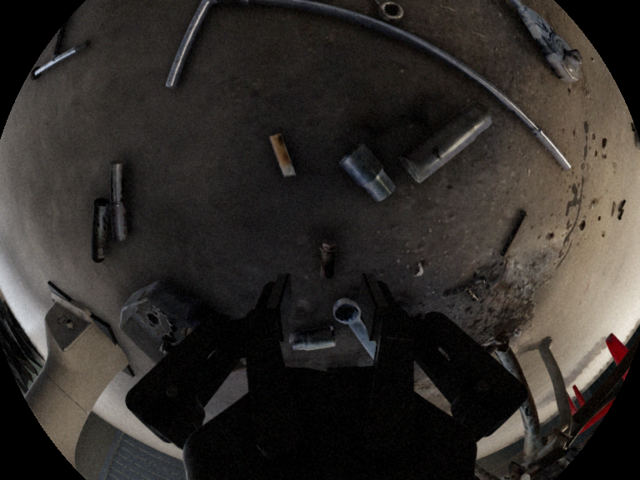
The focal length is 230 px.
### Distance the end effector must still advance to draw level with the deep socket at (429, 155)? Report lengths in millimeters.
19

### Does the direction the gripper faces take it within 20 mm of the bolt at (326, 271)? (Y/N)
Y

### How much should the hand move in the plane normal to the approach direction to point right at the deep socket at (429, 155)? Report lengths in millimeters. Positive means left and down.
[-64, -81]

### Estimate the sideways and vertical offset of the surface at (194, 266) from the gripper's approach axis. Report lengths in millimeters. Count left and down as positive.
[118, 13]

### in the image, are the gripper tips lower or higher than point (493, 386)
higher

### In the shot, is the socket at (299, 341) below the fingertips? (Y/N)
Y

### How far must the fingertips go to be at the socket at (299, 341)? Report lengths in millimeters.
98

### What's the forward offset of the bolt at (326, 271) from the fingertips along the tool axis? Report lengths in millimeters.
40

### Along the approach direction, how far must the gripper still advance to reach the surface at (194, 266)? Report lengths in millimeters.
53

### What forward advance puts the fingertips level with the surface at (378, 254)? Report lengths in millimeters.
50

